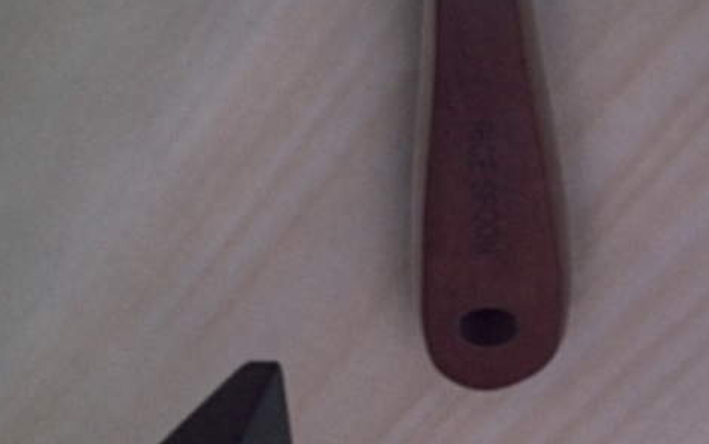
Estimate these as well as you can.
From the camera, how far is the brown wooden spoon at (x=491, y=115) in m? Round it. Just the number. 0.18
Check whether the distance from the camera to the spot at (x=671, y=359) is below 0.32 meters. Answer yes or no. Yes
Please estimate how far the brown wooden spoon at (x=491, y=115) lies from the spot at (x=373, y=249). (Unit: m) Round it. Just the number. 0.04
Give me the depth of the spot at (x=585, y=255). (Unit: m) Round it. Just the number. 0.22
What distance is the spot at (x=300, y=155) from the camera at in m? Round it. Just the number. 0.20
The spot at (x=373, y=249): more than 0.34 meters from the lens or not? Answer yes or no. No
